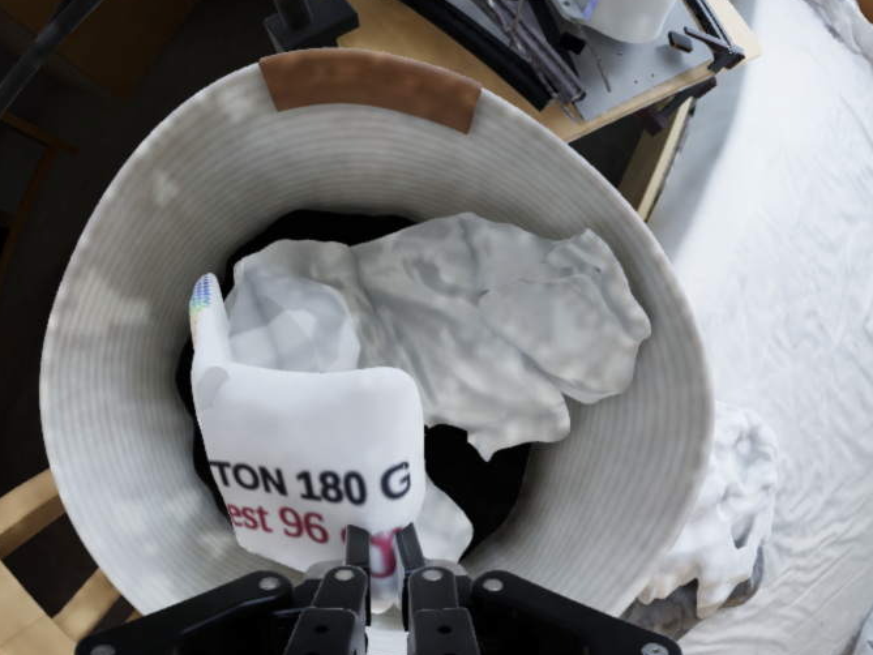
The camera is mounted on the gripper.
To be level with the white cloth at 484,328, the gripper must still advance 6.7 in.
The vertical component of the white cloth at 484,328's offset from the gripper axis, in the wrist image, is 3.0 in up.
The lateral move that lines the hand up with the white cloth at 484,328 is 2.7 in right.
